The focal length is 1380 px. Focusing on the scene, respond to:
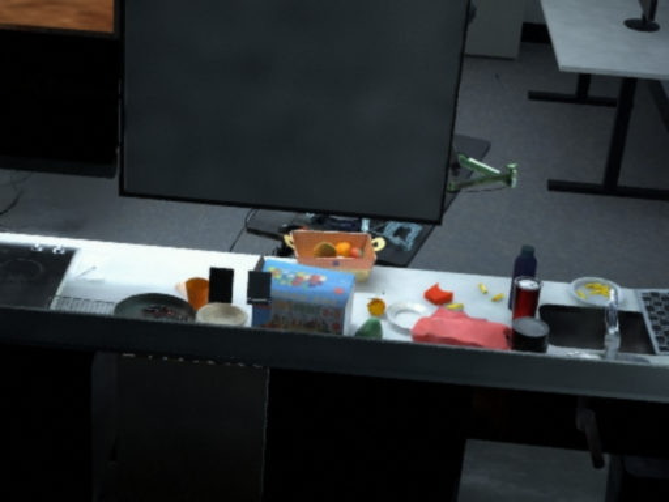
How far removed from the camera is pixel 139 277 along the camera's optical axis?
448.5cm

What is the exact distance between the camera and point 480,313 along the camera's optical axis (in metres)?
4.457

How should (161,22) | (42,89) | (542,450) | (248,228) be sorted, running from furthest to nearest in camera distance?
(542,450) > (248,228) > (42,89) > (161,22)

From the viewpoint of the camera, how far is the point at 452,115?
3730 millimetres

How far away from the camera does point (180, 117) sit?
375.9 cm

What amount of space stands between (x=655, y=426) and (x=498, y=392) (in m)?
0.540

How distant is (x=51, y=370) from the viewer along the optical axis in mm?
4277

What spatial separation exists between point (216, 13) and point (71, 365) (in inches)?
50.27

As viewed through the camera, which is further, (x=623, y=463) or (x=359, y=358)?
(x=623, y=463)

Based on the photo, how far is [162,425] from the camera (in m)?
4.236

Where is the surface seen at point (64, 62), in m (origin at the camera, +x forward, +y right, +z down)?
(3.697, -0.722, -0.505)

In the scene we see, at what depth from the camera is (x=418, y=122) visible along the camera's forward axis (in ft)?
12.249

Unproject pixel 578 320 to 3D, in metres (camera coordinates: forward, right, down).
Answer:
(4.575, 0.807, 0.231)

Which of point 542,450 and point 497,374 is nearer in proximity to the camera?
point 497,374

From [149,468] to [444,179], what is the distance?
4.402ft

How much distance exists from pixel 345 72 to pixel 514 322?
1.022 metres

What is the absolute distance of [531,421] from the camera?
4.659 meters
